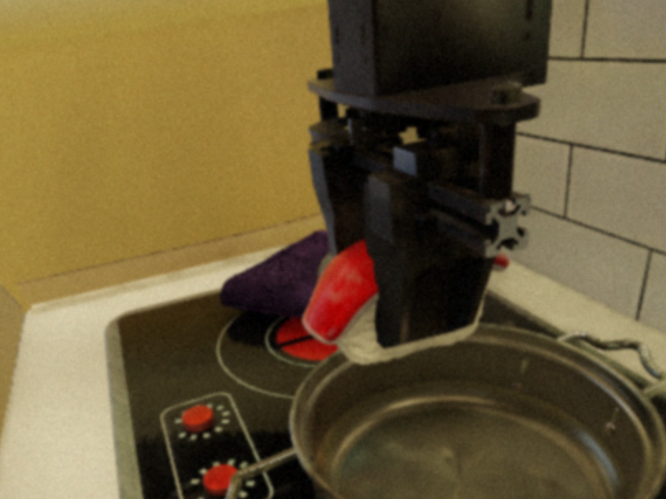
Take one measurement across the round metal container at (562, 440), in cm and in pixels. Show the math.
Physical span ≈ 9.4 cm
Edges: (282, 451), (663, 482)
Span in pixels = √((663 − 282)² + (482 − 451)²) = 382 px
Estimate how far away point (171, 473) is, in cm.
19.9
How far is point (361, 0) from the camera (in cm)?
12.3
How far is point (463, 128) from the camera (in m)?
0.131
